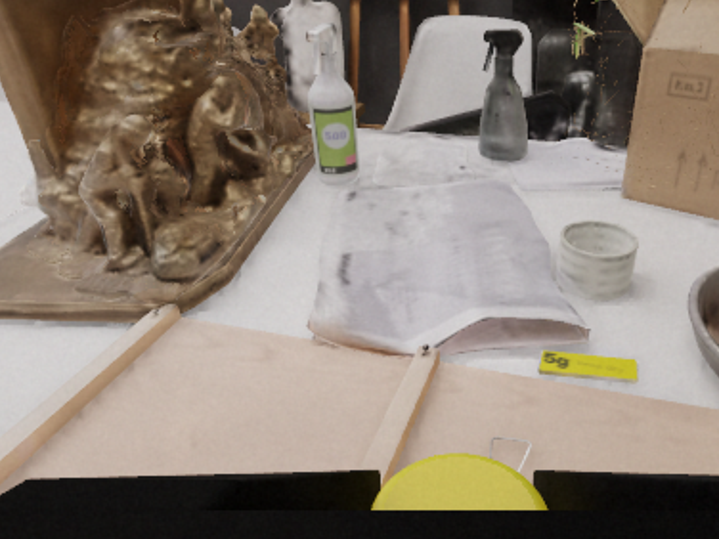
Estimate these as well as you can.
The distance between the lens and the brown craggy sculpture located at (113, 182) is 25.3 inches.
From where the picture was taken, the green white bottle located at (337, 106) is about 32.9 inches away.
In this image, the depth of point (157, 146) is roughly 27.2 inches.
